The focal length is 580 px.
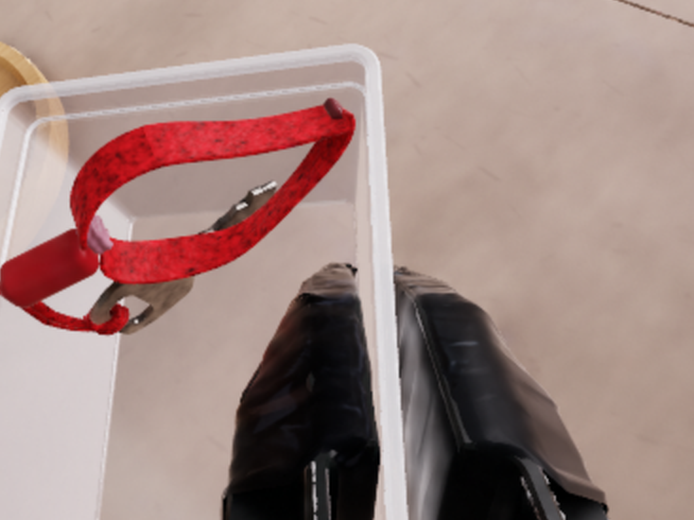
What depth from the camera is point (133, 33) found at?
9.43 inches

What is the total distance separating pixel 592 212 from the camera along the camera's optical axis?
7.79 inches

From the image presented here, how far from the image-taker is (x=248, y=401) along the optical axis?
0.068 m

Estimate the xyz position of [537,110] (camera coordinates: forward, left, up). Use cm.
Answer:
(21.2, -6.5, 5.3)

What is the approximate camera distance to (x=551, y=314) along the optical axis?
187 millimetres

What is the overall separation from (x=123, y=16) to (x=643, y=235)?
0.221 m

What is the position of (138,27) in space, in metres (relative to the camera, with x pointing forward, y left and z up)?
(0.240, 0.092, 0.102)

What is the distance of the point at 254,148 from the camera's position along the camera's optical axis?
0.093 metres

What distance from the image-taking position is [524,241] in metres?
0.196

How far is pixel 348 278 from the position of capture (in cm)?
8.9

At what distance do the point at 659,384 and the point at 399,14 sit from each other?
0.521 ft

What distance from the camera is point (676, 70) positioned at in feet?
0.702

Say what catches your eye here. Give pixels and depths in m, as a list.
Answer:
- red keychain (31, 273): 0.093 m

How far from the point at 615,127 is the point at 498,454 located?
179mm
